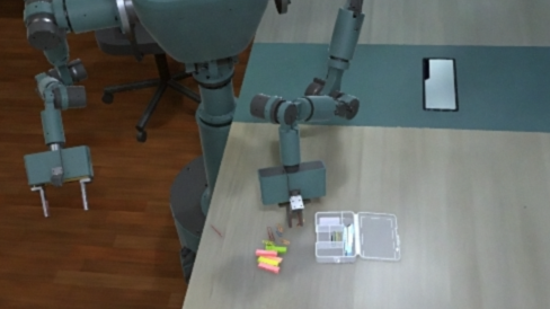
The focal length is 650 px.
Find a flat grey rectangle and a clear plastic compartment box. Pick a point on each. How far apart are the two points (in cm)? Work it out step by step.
Flat grey rectangle: at (440, 95), depth: about 189.9 cm
Clear plastic compartment box: at (372, 228), depth: about 158.8 cm
Difference across the image: about 46.7 cm
Depth difference = 189.9 - 158.8 = 31.1 cm
Total distance = sqrt(difference across the image^2 + depth difference^2) = sqrt(46.7^2 + 31.1^2) = 56.1 cm
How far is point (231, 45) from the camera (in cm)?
169.4
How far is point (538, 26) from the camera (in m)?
2.08
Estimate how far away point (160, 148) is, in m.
2.97
